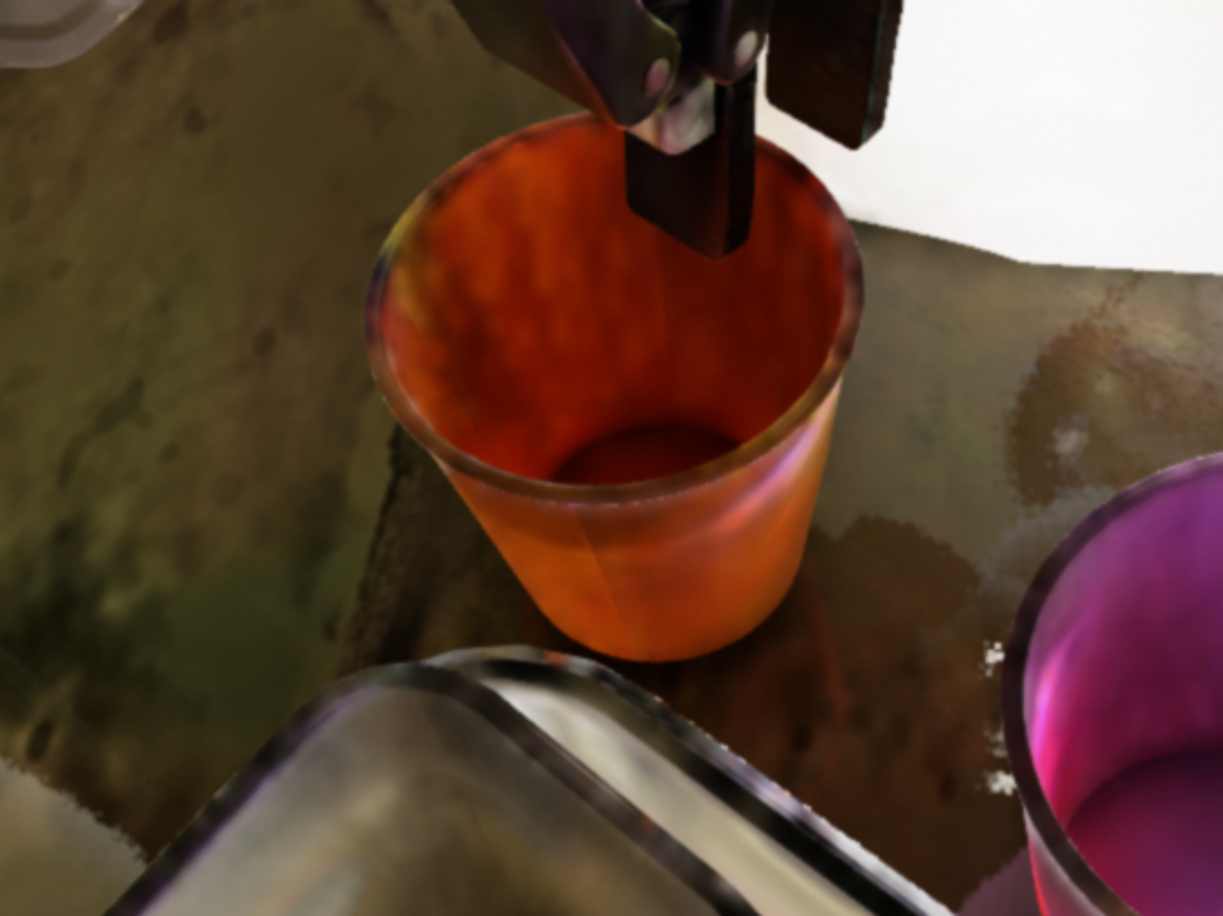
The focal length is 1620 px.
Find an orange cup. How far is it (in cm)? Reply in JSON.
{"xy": [547, 310], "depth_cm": 31.1}
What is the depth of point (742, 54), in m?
0.23
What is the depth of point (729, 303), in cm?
30.6
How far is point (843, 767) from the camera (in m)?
0.31
